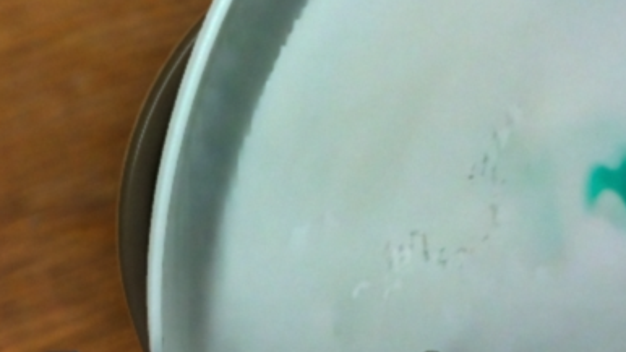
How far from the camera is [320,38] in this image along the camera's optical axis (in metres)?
0.14

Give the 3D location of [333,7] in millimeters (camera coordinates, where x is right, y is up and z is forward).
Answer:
(3, 26, 144)

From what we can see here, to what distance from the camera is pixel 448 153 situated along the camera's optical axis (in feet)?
0.53

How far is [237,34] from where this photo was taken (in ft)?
0.45

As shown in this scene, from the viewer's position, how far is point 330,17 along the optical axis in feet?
0.47

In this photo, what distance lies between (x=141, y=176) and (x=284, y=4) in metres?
0.03

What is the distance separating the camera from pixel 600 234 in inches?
7.21

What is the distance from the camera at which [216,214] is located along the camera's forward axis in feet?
0.48

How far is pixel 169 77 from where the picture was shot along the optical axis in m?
0.14

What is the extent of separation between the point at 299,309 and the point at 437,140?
3.6cm

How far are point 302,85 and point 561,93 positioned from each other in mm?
51

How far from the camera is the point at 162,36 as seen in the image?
0.15 m

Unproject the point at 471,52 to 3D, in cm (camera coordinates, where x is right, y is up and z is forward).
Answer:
(2.6, 2.0, 15.7)

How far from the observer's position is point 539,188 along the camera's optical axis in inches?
6.81

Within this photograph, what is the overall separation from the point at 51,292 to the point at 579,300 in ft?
0.33

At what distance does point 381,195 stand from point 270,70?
31 mm

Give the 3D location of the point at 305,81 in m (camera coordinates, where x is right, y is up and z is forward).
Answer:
(-0.001, 0.014, 0.146)

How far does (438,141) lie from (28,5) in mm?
70
